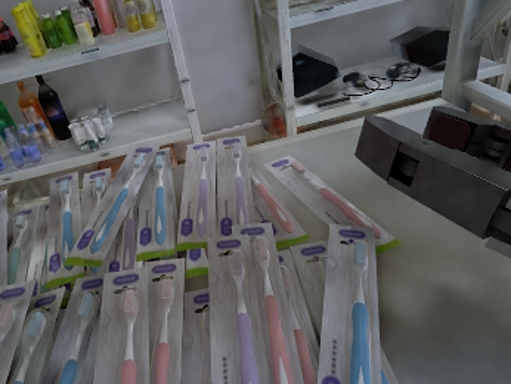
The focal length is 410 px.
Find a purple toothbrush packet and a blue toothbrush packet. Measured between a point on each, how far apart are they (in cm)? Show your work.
Purple toothbrush packet: pixel (232, 285), depth ≈ 38.9 cm
Blue toothbrush packet: pixel (355, 273), depth ≈ 37.8 cm
Gap in the image plane ≈ 11.2 cm
Depth gap = 38.9 − 37.8 = 1.1 cm
Straight-line distance = √(gap in the image plane² + depth gap²) = √(11.2² + 1.1²) = 11.3 cm
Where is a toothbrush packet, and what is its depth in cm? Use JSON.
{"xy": [96, 241], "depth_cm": 47.2}
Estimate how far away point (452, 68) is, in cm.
63.4
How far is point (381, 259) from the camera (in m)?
0.42
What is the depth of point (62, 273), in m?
0.48
